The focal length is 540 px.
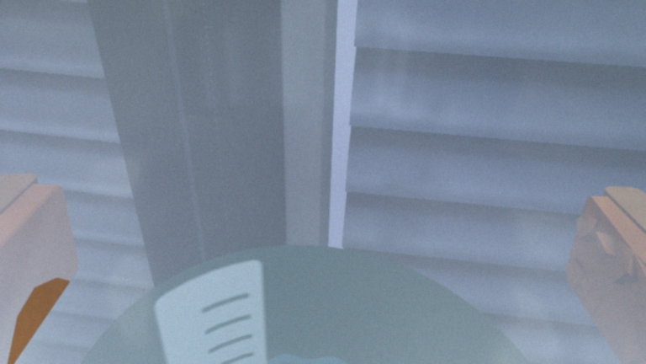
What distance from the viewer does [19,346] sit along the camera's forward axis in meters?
0.056

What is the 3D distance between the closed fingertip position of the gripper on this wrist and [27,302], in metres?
0.033

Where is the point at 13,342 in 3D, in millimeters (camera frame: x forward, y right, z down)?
(54, -31, 16)

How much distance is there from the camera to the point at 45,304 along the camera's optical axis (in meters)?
0.061

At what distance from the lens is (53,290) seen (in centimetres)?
6.2

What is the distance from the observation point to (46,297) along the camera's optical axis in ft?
0.200

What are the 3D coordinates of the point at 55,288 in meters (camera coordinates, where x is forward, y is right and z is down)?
(0.063, -0.031, 0.012)

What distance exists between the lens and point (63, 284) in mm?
65

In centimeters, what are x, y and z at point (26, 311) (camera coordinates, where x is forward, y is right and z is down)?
(5.7, -3.1, 1.3)

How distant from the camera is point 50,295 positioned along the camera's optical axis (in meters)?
0.062

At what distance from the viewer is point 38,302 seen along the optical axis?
5.9cm

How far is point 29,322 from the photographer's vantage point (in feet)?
0.188

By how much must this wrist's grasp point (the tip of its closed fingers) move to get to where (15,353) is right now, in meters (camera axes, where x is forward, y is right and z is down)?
(-0.012, -0.031, 0.011)

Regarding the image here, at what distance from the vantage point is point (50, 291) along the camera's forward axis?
62mm
